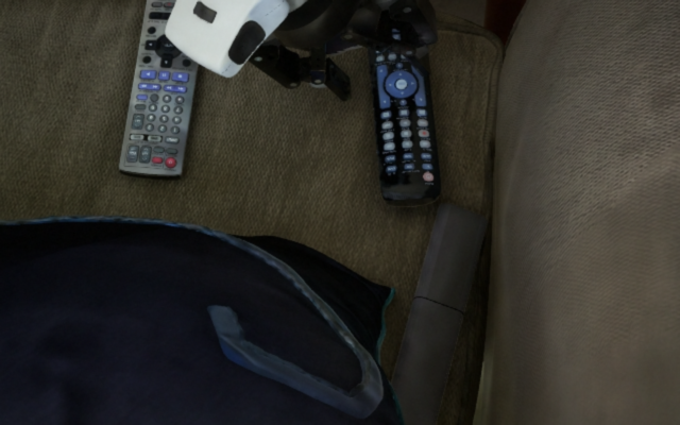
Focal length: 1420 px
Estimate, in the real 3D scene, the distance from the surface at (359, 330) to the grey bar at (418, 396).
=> 140 mm.
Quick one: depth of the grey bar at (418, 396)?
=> 1036 mm.
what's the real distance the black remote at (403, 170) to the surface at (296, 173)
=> 89 mm.
